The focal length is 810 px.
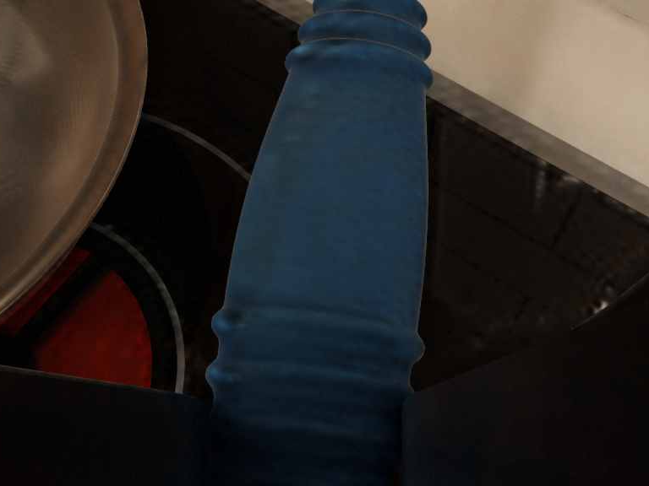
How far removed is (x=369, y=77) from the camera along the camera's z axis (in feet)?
0.314

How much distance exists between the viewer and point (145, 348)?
13.1 cm

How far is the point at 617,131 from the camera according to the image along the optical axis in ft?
0.498

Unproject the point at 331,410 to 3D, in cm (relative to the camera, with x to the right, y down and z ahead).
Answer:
(0.1, 1.7, 8.1)

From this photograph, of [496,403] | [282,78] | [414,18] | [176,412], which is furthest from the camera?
[282,78]

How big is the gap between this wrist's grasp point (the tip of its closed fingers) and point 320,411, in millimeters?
8

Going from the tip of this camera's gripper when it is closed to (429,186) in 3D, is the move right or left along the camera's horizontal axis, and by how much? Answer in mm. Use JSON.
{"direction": "right", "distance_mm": 21}

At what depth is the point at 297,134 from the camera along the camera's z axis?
0.092m

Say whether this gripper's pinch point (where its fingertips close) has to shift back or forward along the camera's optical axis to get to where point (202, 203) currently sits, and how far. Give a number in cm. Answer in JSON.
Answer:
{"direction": "forward", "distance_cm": 5.5}

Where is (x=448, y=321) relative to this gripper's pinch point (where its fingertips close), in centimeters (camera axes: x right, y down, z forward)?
(2.3, -0.8, 4.4)

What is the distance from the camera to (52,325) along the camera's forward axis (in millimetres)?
133

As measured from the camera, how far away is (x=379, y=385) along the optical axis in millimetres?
82

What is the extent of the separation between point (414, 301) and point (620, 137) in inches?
3.28

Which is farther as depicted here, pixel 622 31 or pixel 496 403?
pixel 622 31

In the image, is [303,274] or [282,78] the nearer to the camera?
[303,274]

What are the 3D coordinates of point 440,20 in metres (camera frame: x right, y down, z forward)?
(0.024, -0.045, 0.165)

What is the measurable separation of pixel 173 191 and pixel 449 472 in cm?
10.6

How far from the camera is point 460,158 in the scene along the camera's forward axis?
0.476 ft

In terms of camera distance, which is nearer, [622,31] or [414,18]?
[414,18]

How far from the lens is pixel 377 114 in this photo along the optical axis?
93mm

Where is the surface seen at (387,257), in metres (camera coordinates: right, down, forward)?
(0.007, 0.002, 0.086)

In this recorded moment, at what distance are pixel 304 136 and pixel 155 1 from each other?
8.6 cm

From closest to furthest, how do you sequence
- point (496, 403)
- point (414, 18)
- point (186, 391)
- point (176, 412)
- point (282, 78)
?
1. point (496, 403)
2. point (176, 412)
3. point (414, 18)
4. point (186, 391)
5. point (282, 78)

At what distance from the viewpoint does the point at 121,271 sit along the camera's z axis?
137 millimetres

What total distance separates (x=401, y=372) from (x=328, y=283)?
12 millimetres

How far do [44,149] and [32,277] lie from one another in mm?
50
